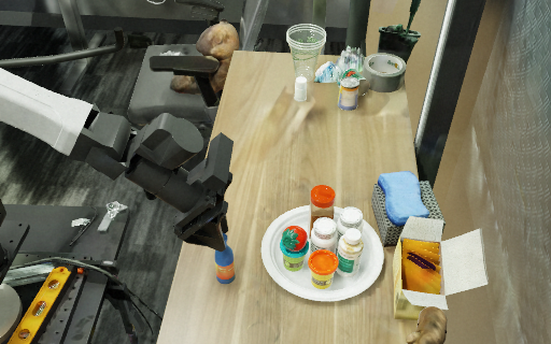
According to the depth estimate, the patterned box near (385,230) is 1024 mm from the camera.
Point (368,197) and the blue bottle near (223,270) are 350 mm apart.
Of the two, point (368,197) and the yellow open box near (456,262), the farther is point (368,197).
